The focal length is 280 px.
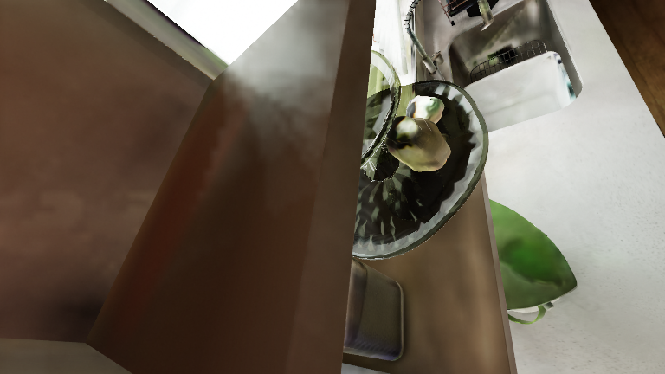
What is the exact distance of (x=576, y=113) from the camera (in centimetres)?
88.1

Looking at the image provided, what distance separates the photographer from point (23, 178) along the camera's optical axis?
0.283 meters

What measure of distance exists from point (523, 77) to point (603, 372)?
1.059 metres

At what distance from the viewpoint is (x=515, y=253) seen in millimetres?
633

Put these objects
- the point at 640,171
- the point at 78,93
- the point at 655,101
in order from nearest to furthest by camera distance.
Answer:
the point at 78,93 → the point at 640,171 → the point at 655,101

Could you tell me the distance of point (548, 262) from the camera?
1.931 ft

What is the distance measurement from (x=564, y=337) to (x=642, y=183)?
0.440 meters

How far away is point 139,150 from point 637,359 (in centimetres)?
103.2

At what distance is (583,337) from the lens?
2.167 feet

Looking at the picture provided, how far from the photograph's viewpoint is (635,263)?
2.152 feet

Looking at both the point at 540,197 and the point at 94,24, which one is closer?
the point at 94,24

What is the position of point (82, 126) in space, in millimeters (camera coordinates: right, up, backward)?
(-298, 72, -329)

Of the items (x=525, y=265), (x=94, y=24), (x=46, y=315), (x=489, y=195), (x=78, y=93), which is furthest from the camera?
(x=489, y=195)

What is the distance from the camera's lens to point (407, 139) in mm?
327

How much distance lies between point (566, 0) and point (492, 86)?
0.378 m

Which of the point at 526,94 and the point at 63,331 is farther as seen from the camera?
the point at 526,94

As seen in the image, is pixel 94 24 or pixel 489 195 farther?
pixel 489 195

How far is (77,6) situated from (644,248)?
117.4cm

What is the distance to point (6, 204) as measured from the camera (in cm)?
27.0

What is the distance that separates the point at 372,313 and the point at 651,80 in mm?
2229

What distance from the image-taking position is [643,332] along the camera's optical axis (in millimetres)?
604

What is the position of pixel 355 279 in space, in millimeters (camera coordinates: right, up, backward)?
(30, -119, -356)

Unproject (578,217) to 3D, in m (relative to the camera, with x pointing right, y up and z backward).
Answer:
(0.682, -0.085, -0.764)
